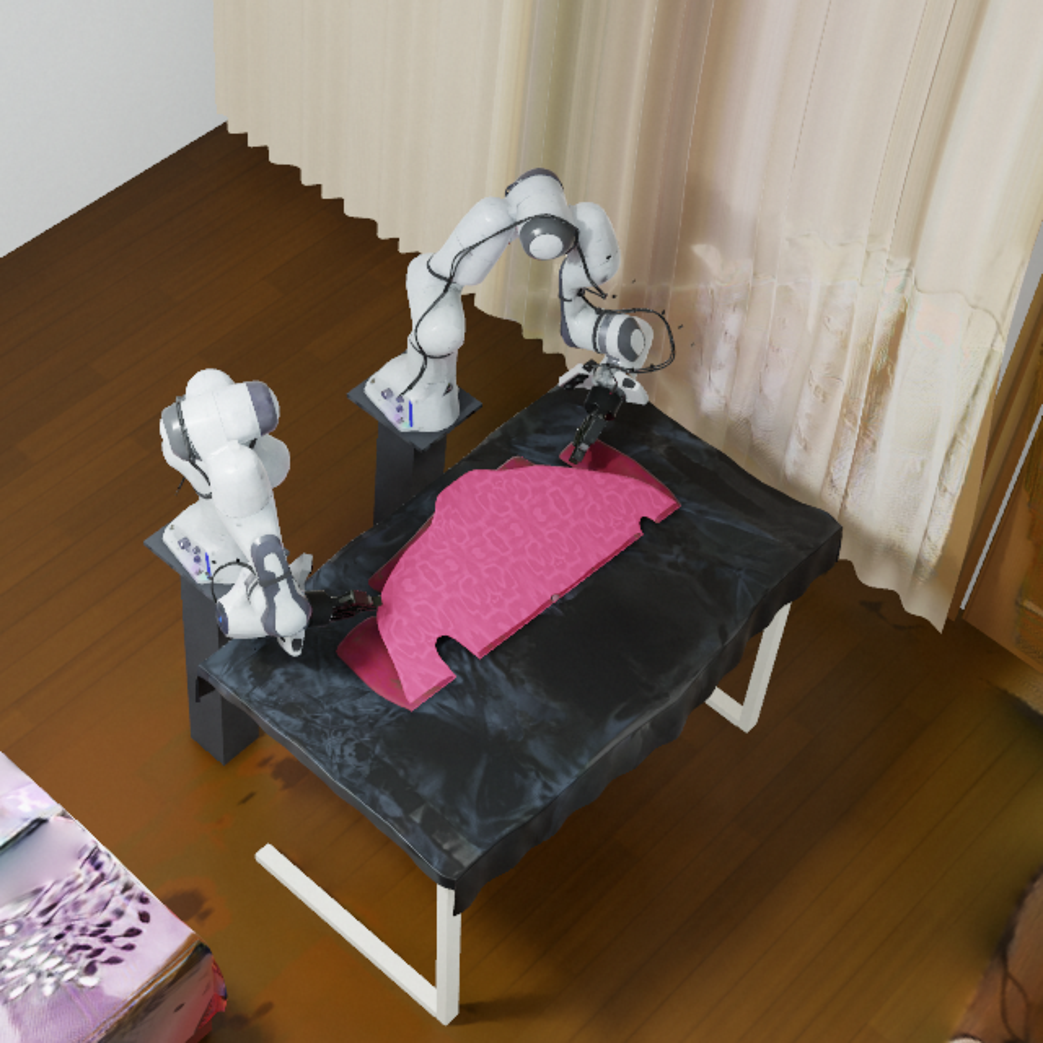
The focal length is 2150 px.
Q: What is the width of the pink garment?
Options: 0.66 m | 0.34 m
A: 0.34 m
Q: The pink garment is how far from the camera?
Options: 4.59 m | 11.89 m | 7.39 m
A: 4.59 m
